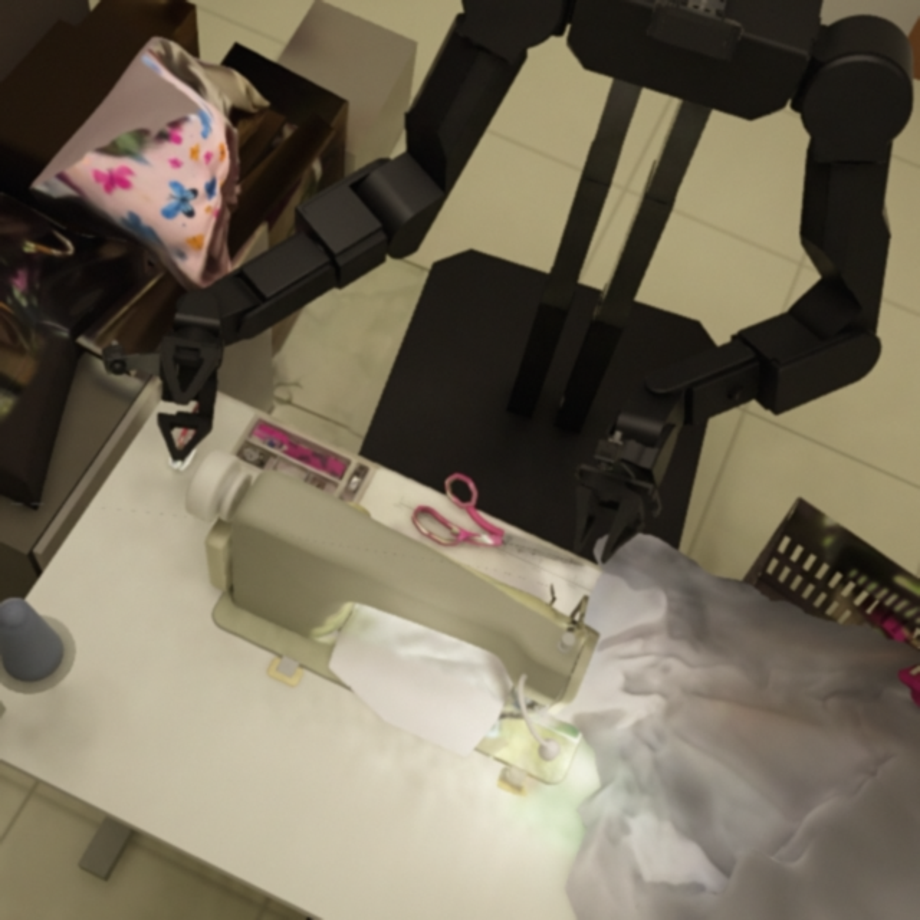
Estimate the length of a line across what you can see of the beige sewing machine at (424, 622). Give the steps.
Real size: about 46.3 cm
Edge pixels: (212, 525), (577, 693)
Size in pixels = sqrt((577 - 212)^2 + (693 - 525)^2) = 402 px
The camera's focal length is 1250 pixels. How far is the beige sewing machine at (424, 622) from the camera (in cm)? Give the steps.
Distance = focal length * real size / size in pixels = 1250 * 46.3 / 402 = 144.0 cm
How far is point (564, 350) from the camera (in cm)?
243.9
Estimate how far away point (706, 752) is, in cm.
152.0
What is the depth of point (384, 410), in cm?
232.5
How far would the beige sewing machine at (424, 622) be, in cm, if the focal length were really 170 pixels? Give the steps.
Distance = focal length * real size / size in pixels = 170 * 46.3 / 402 = 19.6 cm
